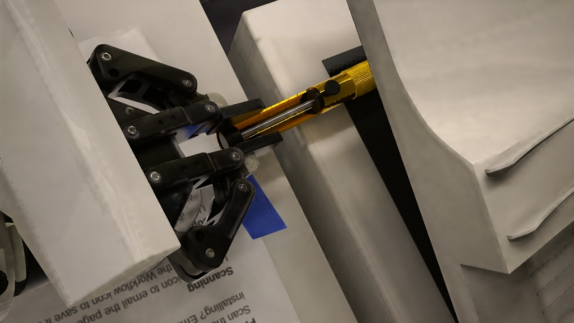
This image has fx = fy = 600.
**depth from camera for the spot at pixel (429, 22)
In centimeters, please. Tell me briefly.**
27.5cm from the camera.

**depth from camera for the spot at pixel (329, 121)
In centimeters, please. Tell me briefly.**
40.8cm from the camera.

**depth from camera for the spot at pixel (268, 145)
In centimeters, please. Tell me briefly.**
35.7cm from the camera.

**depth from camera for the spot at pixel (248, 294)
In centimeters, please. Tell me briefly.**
37.9cm from the camera.

